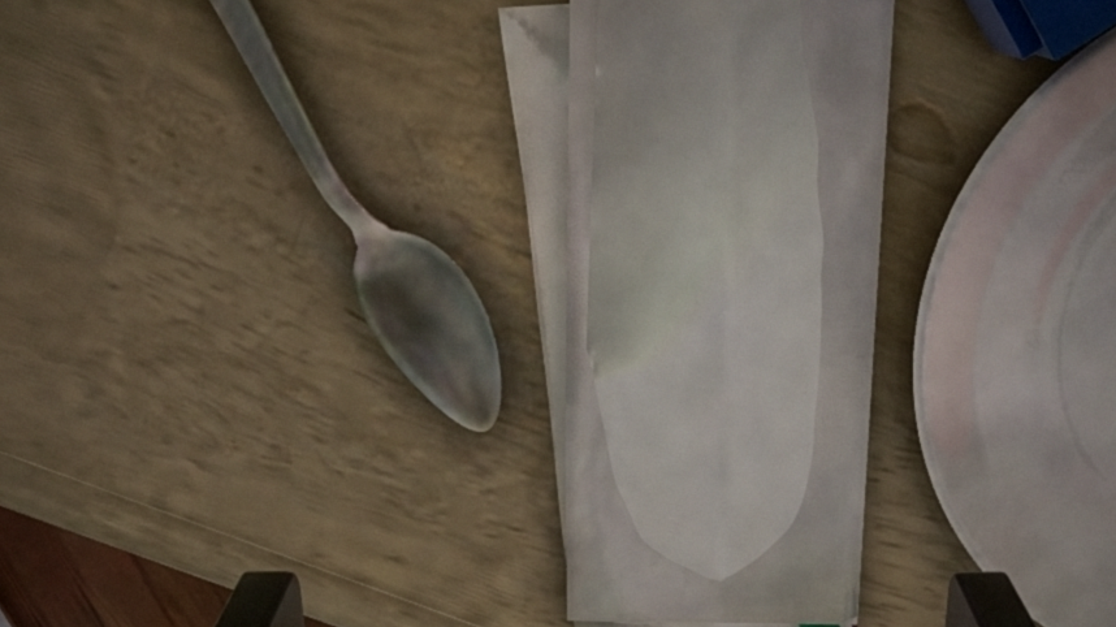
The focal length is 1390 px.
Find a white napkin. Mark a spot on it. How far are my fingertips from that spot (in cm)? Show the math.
Where the fingertips would meet: at (627, 595), depth ≈ 19.9 cm
White napkin: at (637, 113), depth ≈ 31.3 cm
Ahead = object depth - fingertip depth = 31.3 - 19.9 = 11.4 cm
Right of the fingertips ≈ 0.3 cm
Down from the fingertips ≈ -9.0 cm
Straight-line distance = sqrt(ahead^2 + right^2 + down^2) = sqrt(11.4^2 + 0.3^2 + (-9.0)^2) = 14.5 cm
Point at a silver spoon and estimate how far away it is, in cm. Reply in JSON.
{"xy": [449, 321], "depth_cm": 33.0}
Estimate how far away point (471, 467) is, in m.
0.343
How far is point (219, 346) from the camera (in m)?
0.333
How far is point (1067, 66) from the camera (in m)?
0.297
